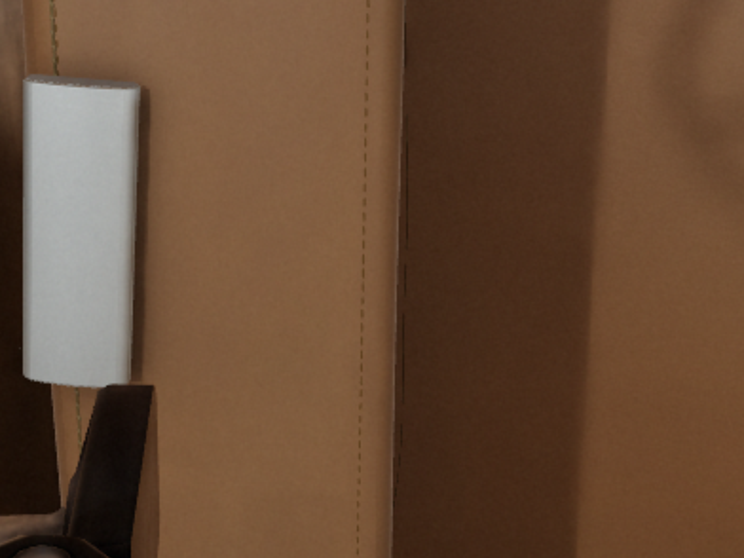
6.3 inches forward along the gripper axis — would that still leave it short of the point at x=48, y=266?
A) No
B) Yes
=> B)
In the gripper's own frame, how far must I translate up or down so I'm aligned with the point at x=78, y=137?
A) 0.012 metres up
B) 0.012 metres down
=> B)
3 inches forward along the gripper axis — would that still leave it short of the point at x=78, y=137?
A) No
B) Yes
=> B)
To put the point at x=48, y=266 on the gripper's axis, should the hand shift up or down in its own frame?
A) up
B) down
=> B)
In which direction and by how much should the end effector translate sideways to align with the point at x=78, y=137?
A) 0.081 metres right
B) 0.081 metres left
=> B)
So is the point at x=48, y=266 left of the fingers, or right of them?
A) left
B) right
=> A)
